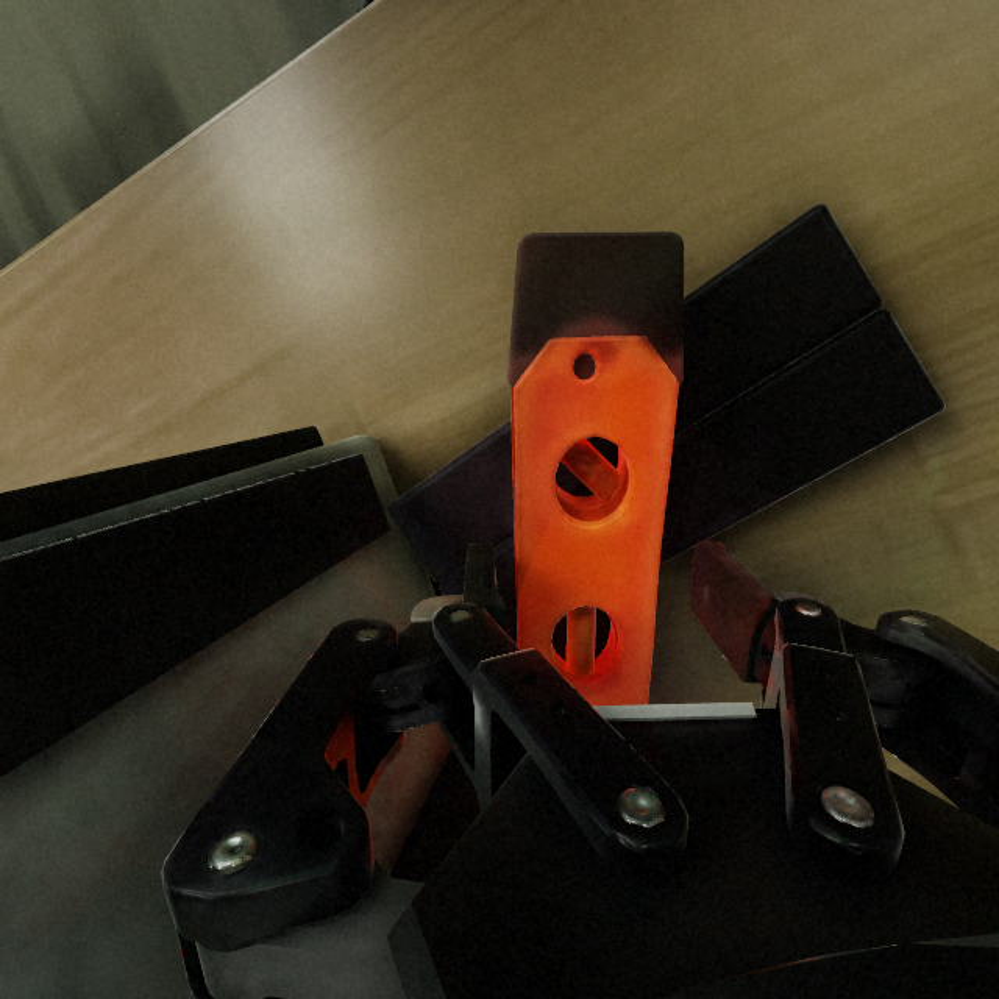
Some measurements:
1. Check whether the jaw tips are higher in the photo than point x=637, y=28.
no
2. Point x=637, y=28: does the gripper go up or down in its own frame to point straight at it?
up
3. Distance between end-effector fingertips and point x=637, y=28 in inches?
6.0 inches
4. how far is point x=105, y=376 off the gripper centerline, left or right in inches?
7.2 inches left
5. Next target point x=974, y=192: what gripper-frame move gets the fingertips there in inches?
3.9 inches right / 4.0 inches up / 0.6 inches forward
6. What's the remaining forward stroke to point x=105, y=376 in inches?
3.4 inches
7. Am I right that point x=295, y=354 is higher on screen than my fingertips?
yes
